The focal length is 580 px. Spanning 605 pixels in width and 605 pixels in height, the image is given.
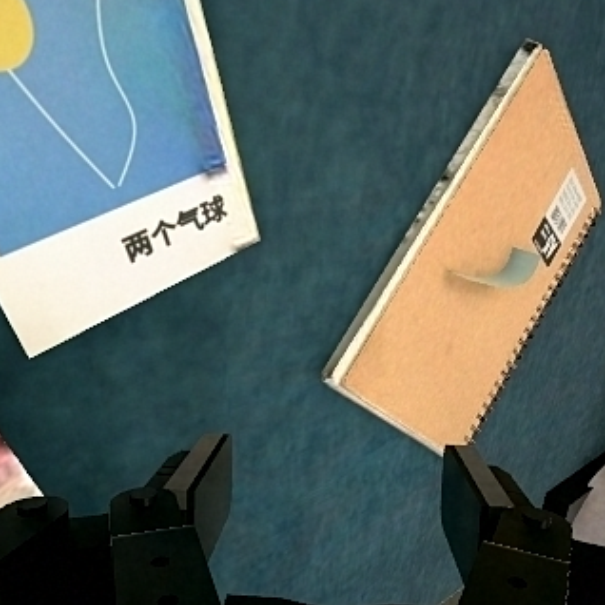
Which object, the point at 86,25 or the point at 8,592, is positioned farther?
the point at 86,25

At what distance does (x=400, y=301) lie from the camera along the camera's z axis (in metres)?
0.29

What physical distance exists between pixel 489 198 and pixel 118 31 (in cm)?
21.5

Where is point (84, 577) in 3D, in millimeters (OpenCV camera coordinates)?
(-38, 48, 101)

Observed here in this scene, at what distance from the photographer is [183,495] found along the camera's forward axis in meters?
0.12

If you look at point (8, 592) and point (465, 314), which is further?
point (465, 314)

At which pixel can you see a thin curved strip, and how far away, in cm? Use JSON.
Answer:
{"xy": [516, 276], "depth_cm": 33.8}

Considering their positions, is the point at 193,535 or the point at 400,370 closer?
the point at 193,535

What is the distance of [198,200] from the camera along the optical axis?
21.0 centimetres

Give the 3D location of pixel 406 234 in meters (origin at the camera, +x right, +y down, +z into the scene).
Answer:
(0.053, -0.035, 0.293)

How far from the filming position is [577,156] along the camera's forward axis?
1.196 feet

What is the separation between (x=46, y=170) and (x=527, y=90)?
0.25m

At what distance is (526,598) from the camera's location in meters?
0.07

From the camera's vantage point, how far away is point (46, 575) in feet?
0.33

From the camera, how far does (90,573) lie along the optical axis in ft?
0.33

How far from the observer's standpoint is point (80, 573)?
0.10m

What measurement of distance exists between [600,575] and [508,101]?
26.3 centimetres

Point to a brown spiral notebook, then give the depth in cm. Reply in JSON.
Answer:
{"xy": [539, 174], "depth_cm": 34.2}

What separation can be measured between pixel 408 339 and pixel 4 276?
199 mm
